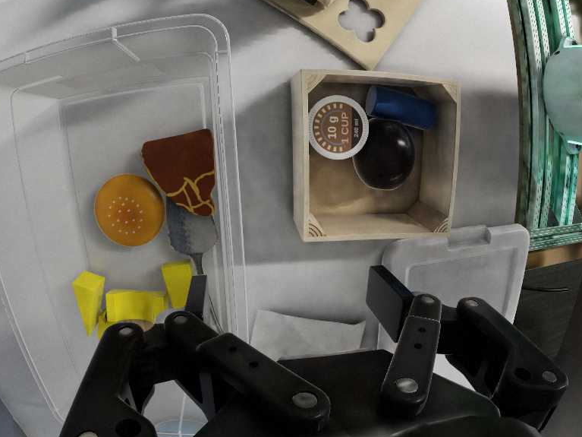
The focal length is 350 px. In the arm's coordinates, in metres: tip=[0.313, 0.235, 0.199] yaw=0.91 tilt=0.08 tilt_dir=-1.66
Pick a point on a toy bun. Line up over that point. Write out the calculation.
Toy bun: pixel (137, 215)
Going straight down, the gripper lands at: (269, 203)
Gap right in the picture ≈ -0.120 m
Gap up in the picture ≈ -0.002 m
Picture right, in the arm's axes = (cos(yaw), sin(yaw)) = (cos(0.91), sin(0.91)) = (0.614, 0.790)
Picture up, in the arm's axes = (-sin(yaw), cos(yaw)) = (-0.790, 0.614)
Move = gap right * picture right + gap up * picture up = -0.120 * (0.614, 0.790) + (-0.002) * (-0.790, 0.614) = (-0.072, -0.096) m
New position = tip + move = (0.313, 0.235) + (-0.072, -0.096) = (0.241, 0.139) m
Distance to move = sqrt((-0.072)^2 + (-0.096)^2) = 0.120 m
Lined up before moving (within 0.02 m)? 0.120 >= 0.02, so no
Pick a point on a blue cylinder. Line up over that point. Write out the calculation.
Blue cylinder: pixel (401, 112)
Going straight down, the gripper lands at: (269, 203)
Gap right in the picture ≈ 0.112 m
Gap up in the picture ≈ 0.089 m
Picture right, in the arm's axes = (cos(yaw), sin(yaw)) = (cos(0.91), sin(0.91)) = (0.614, 0.790)
Picture up, in the arm's axes = (-sin(yaw), cos(yaw)) = (-0.790, 0.614)
Move = gap right * picture right + gap up * picture up = 0.112 * (0.614, 0.790) + 0.089 * (-0.790, 0.614) = (-0.002, 0.143) m
New position = tip + move = (0.313, 0.235) + (-0.002, 0.143) = (0.311, 0.378) m
Distance to move = sqrt((-0.002)^2 + 0.143^2) = 0.143 m
Lined up before moving (within 0.02 m)? 0.143 >= 0.02, so no
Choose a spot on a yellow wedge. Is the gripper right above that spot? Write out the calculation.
Yellow wedge: pixel (89, 307)
Going straight down, the gripper lands at: (269, 203)
Gap right in the picture ≈ -0.184 m
Gap up in the picture ≈ -0.091 m
Picture right, in the arm's axes = (cos(yaw), sin(yaw)) = (cos(0.91), sin(0.91)) = (0.614, 0.790)
Picture up, in the arm's axes = (-sin(yaw), cos(yaw)) = (-0.790, 0.614)
Move = gap right * picture right + gap up * picture up = -0.184 * (0.614, 0.790) + (-0.091) * (-0.790, 0.614) = (-0.041, -0.201) m
New position = tip + move = (0.313, 0.235) + (-0.041, -0.201) = (0.272, 0.034) m
Distance to move = sqrt((-0.041)^2 + (-0.201)^2) = 0.205 m
Lined up (within 0.02 m)? 0.205 >= 0.02, so no
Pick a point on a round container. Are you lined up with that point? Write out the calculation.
Round container: pixel (345, 137)
Going straight down, the gripper lands at: (269, 203)
Gap right in the picture ≈ 0.057 m
Gap up in the picture ≈ 0.065 m
Picture right, in the arm's axes = (cos(yaw), sin(yaw)) = (cos(0.91), sin(0.91)) = (0.614, 0.790)
Picture up, in the arm's axes = (-sin(yaw), cos(yaw)) = (-0.790, 0.614)
Move = gap right * picture right + gap up * picture up = 0.057 * (0.614, 0.790) + 0.065 * (-0.790, 0.614) = (-0.016, 0.085) m
New position = tip + move = (0.313, 0.235) + (-0.016, 0.085) = (0.297, 0.320) m
Distance to move = sqrt((-0.016)^2 + 0.085^2) = 0.086 m
Lined up (within 0.02 m)? 0.086 >= 0.02, so no
